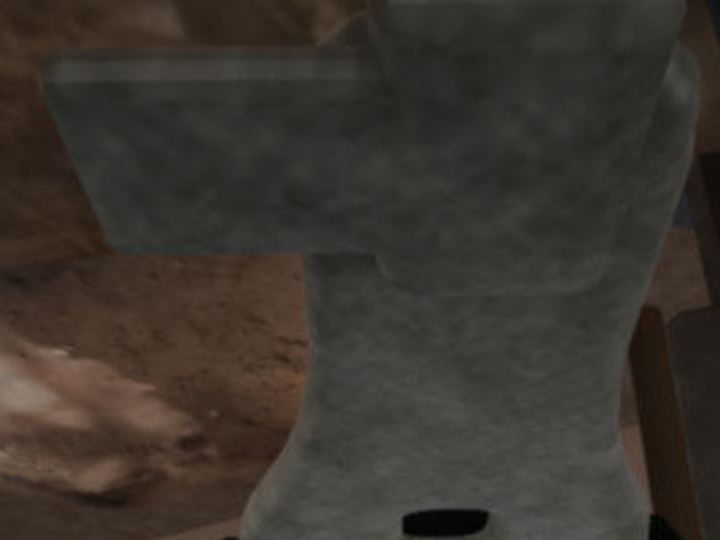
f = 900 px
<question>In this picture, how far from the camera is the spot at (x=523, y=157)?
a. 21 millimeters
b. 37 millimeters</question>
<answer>b. 37 millimeters</answer>
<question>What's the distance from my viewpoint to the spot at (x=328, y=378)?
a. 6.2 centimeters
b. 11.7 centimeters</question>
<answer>a. 6.2 centimeters</answer>
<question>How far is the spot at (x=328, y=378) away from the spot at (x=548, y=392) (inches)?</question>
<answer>0.6 inches</answer>
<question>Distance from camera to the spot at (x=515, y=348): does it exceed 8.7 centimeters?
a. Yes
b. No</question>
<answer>b. No</answer>
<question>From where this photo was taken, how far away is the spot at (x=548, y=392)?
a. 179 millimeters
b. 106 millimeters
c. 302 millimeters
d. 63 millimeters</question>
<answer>d. 63 millimeters</answer>
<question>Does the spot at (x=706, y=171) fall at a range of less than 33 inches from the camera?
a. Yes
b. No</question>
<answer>a. Yes</answer>
